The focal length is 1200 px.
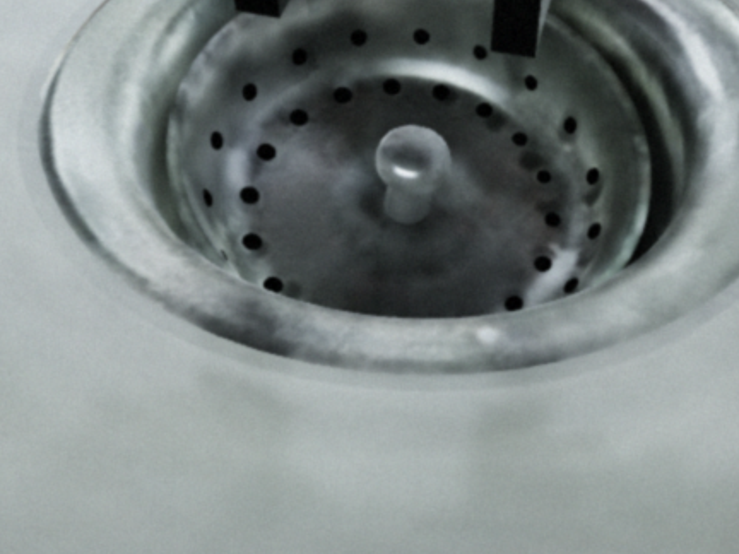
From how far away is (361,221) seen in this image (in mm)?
210

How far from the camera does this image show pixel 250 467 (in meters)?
0.13

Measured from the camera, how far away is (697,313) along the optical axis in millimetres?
153

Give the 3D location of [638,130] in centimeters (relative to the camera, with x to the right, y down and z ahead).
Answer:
(4.5, -2.4, 20.1)

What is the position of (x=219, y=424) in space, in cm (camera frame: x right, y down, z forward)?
(-1.7, 1.6, 13.3)

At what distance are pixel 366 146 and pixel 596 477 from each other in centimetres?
10.4

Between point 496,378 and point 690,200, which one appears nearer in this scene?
point 496,378

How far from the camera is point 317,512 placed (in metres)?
0.12

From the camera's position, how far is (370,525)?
0.400 feet

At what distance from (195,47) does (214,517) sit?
104 millimetres

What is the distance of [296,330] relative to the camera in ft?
0.50

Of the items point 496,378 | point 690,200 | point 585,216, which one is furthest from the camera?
point 585,216

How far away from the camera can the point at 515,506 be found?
124mm

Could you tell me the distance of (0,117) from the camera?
17.8 centimetres

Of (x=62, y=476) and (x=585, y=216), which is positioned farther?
(x=585, y=216)

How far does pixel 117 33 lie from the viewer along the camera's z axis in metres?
0.20

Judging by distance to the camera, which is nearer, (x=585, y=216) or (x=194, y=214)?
(x=194, y=214)

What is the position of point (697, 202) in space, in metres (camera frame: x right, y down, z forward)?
(0.047, -0.011, 0.171)

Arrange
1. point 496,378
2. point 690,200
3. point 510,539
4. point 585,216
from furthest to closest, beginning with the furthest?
1. point 585,216
2. point 690,200
3. point 496,378
4. point 510,539

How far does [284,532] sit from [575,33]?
0.400 ft

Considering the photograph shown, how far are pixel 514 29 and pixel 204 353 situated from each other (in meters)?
0.06

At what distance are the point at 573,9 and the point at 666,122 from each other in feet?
0.09

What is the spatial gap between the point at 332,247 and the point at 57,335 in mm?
72
